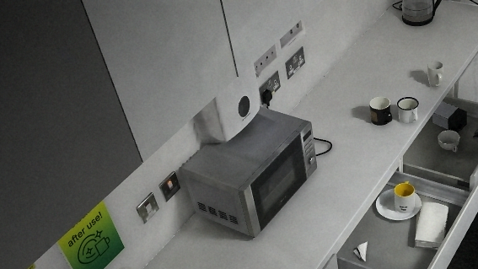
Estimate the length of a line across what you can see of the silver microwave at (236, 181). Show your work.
Real span ≈ 51.1 cm
Opposite edges: (205, 217), (295, 117)
Span in pixels = √((295 − 205)² + (217 − 117)²) = 135 px
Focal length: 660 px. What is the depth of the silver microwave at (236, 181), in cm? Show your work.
Depth = focal length × real span / span in pixels = 660 × 51.1 / 135 = 249.8 cm
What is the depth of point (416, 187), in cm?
281.2
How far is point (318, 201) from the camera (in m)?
2.566
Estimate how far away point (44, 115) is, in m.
1.485
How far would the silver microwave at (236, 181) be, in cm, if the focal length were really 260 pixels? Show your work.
Depth = focal length × real span / span in pixels = 260 × 51.1 / 135 = 98.4 cm
